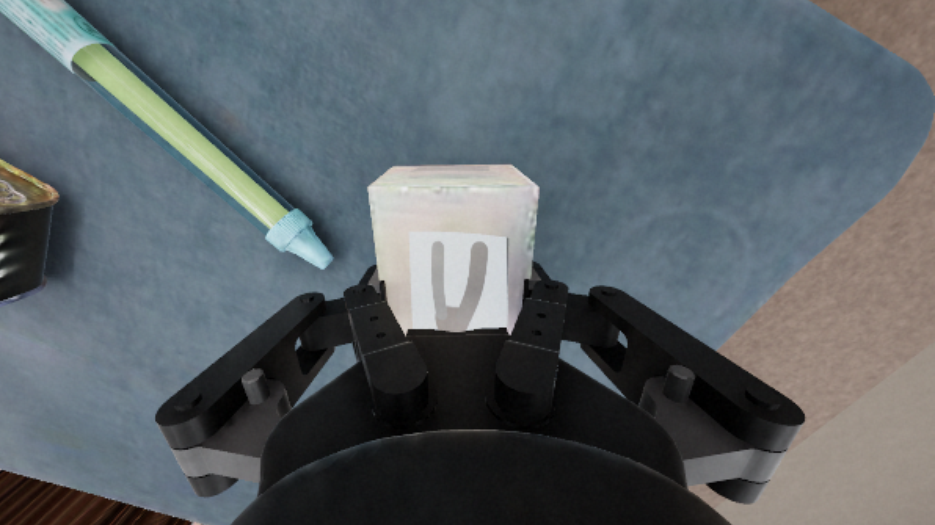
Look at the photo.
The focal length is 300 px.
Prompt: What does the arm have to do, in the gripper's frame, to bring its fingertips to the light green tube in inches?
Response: left: 7.4 in / up: 3.4 in / forward: 2.1 in

